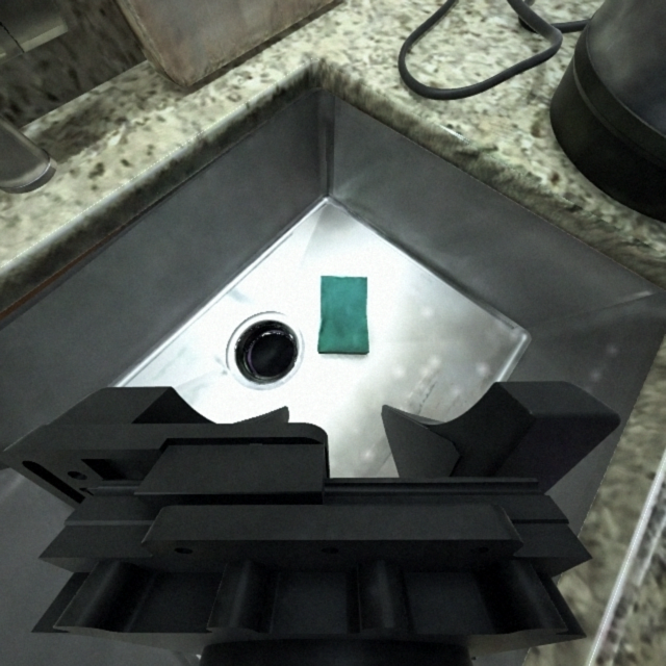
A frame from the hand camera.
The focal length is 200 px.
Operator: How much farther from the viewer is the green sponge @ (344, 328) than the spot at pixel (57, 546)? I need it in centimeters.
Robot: 23.6
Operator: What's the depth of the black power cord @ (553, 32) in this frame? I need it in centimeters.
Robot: 18.3
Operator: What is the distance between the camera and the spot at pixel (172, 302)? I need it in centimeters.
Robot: 24.8
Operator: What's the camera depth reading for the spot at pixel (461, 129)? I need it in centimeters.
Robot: 17.7
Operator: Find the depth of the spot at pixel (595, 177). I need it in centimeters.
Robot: 15.9
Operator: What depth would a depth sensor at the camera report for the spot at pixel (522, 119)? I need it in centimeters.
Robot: 18.2
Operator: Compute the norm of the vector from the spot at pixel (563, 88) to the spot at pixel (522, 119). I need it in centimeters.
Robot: 2.8
